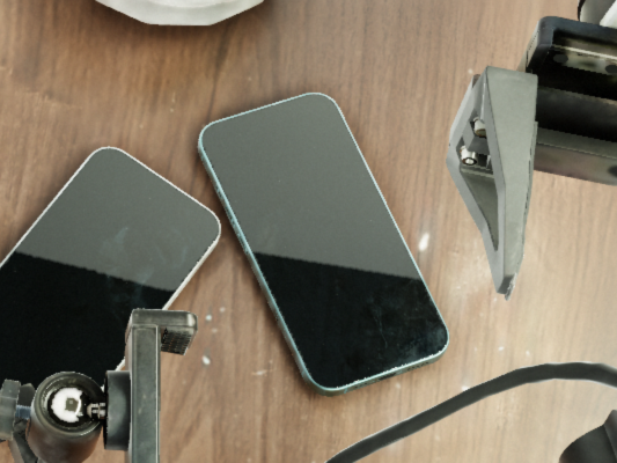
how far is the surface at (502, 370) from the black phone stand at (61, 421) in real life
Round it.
1 foot.

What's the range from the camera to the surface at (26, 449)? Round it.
4 feet.

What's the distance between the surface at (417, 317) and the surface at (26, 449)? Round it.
1 foot.

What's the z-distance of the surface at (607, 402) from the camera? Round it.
4 feet.

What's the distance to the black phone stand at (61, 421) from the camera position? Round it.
3 feet.

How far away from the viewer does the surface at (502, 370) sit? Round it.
4 feet.

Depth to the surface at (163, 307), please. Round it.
4 feet.

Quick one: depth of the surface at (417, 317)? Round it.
4 feet.

